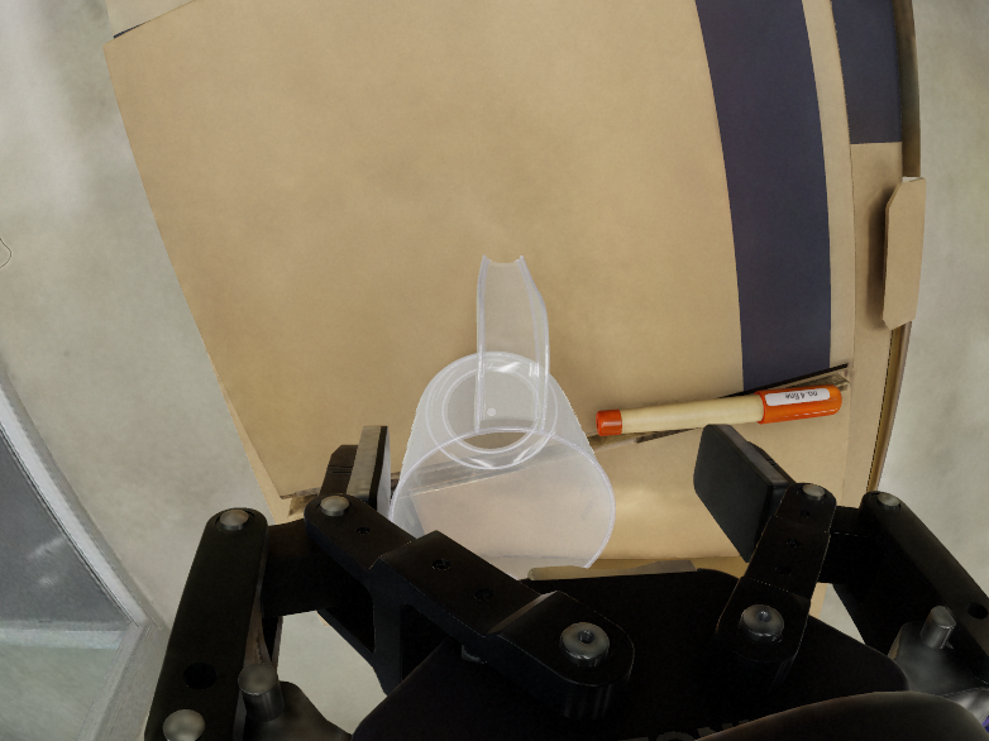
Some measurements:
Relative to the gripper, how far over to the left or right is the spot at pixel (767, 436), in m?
right: 0.145 metres

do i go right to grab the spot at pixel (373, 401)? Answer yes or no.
no

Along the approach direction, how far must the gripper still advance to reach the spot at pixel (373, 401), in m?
0.113 metres

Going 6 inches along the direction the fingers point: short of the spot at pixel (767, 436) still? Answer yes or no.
no

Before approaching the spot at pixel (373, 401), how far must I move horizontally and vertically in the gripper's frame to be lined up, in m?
left: 0.059 metres and down: 0.035 metres

